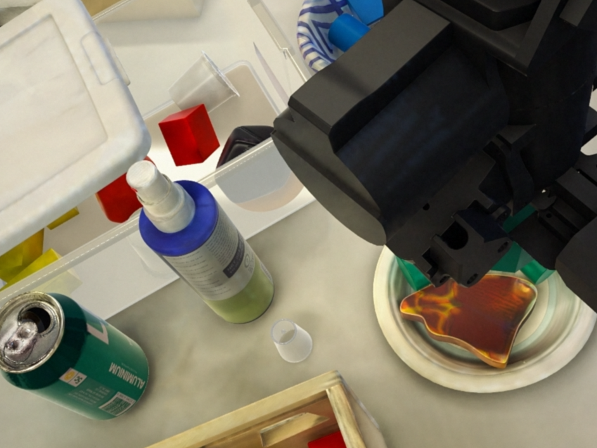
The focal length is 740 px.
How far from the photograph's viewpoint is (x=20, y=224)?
0.492m

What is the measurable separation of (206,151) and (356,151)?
15.86 inches

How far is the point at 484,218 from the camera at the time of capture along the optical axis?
0.302 m

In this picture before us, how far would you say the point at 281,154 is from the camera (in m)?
0.272

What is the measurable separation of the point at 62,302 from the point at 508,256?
0.918ft

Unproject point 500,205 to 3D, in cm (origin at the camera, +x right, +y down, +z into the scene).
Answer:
(8.4, -0.8, 30.7)

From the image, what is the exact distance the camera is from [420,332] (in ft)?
1.716

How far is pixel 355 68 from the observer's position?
0.226 meters

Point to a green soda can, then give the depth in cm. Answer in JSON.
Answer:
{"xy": [84, 370], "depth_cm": 47.8}

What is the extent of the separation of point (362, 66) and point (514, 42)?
45 millimetres

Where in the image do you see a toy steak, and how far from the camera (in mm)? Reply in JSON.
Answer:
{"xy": [486, 326], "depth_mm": 499}

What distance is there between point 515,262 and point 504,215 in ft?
0.409

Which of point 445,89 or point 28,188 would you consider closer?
point 445,89

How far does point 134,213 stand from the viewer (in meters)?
0.575

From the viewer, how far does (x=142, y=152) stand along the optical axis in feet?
1.629

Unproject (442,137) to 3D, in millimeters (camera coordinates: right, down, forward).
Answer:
(46, -27, 235)

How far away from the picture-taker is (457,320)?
50.5cm

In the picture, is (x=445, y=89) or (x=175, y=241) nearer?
(x=445, y=89)

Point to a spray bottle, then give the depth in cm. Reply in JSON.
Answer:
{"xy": [200, 260], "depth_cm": 46.0}

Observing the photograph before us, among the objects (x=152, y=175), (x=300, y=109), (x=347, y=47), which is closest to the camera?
(x=300, y=109)

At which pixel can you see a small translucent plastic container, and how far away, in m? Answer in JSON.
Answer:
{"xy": [301, 348], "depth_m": 0.528}
